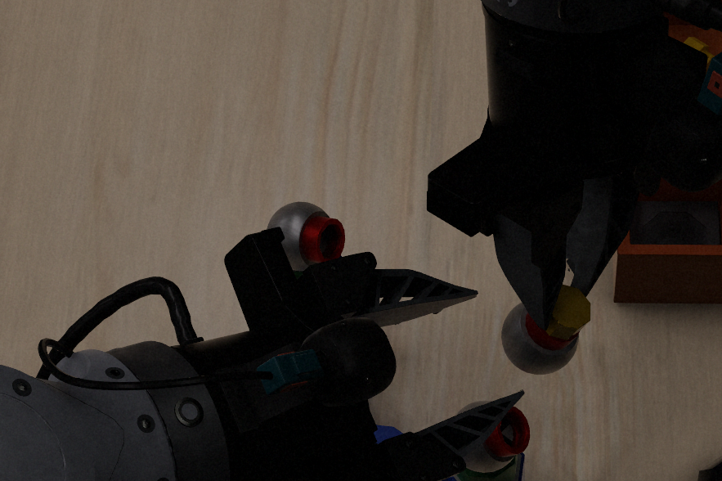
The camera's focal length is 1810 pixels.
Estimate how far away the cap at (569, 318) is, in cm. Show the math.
Physical size ~ 2.2 cm
Edges: (563, 338), (580, 290)
Size in pixels = sqrt((580 - 563)**2 + (338 - 290)**2) = 51 px
Distance from the camera = focal length * physical size / size in pixels = 1810 * 2.2 / 51 = 78.1 cm
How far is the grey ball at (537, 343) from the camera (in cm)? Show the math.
Physical size ~ 3.3 cm
Edges: (502, 327), (570, 359)
Size in pixels = sqrt((570 - 502)**2 + (359 - 327)**2) = 75 px
Distance from the camera = focal length * physical size / size in pixels = 1810 * 3.3 / 75 = 79.6 cm
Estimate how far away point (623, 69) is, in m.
0.654
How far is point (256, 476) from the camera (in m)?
0.672
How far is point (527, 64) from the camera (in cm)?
65.9
